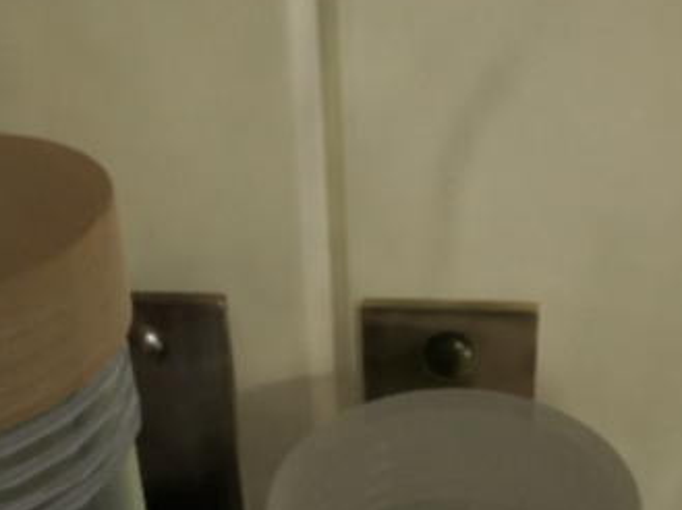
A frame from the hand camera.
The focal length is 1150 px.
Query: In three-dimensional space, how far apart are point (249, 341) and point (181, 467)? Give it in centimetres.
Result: 2.6 cm.
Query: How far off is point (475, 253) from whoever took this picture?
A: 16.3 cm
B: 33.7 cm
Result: A: 16.3 cm
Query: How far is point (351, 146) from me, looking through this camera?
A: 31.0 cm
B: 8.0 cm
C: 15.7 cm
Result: C: 15.7 cm
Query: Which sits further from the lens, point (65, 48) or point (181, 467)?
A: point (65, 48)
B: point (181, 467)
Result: B: point (181, 467)
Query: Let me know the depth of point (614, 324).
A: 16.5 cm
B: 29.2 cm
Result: A: 16.5 cm
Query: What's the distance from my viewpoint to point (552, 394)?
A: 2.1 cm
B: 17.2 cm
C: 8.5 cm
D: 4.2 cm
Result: B: 17.2 cm
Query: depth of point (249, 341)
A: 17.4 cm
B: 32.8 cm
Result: A: 17.4 cm
